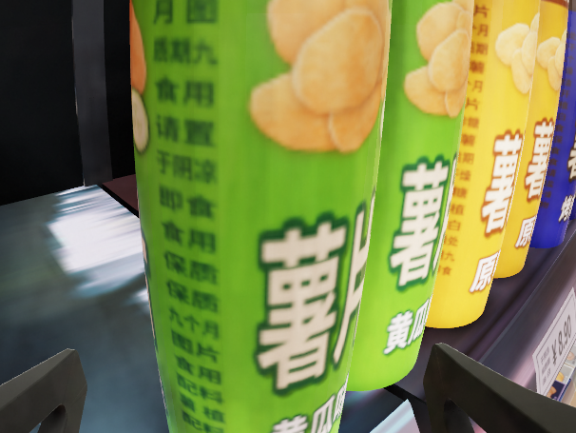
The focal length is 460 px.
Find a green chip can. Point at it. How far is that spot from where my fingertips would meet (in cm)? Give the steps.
Where the fingertips would meet: pixel (253, 374), depth: about 10.5 cm
Green chip can: pixel (285, 146), depth: about 9.4 cm
Ahead = object depth - fingertip depth = 9.4 - 10.5 = -1.1 cm
Right of the fingertips: about 0.8 cm
Down from the fingertips: about -5.5 cm
Straight-line distance = sqrt(ahead^2 + right^2 + down^2) = sqrt((-1.1)^2 + 0.8^2 + (-5.5)^2) = 5.7 cm
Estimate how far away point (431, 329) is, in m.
0.230
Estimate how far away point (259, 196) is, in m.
0.097
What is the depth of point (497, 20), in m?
0.178
